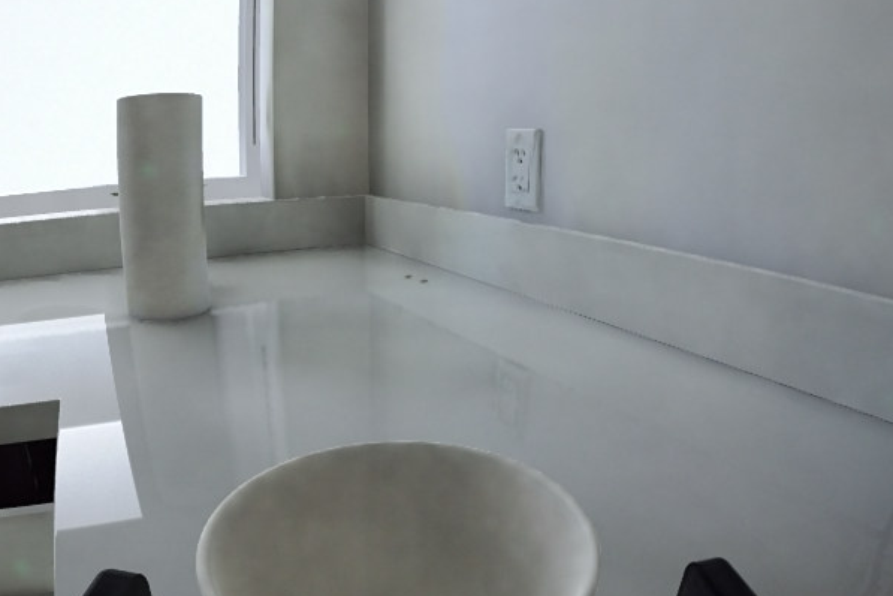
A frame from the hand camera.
[INFO] pixel (x=608, y=568) left-right relation to gripper: right
[INFO] fingers to pixel (x=608, y=568) forward along the approach axis: 15 centimeters
[INFO] tool tip to pixel (x=93, y=527): 27 centimeters
